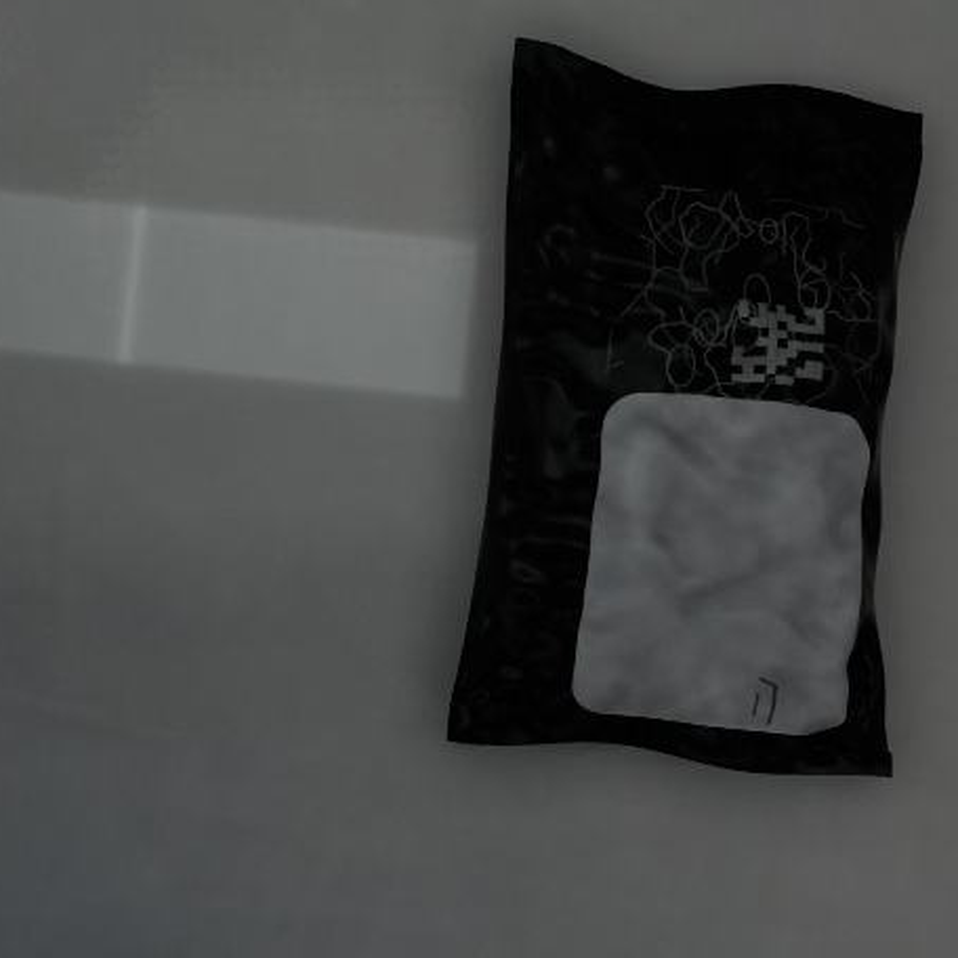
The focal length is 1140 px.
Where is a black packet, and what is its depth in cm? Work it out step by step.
Position in the image: (746, 429)
Endpoints: (669, 753), (734, 86)
Size in the image = √((734 − 669)² + (753 − 86)²) = 670 px
True size ≈ 12.8 cm
Distance = focal length × true size ÷ size in the image = 1140 × 12.8 ÷ 670 = 21.8 cm
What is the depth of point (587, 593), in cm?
20.5
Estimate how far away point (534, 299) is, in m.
0.210
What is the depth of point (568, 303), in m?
0.208
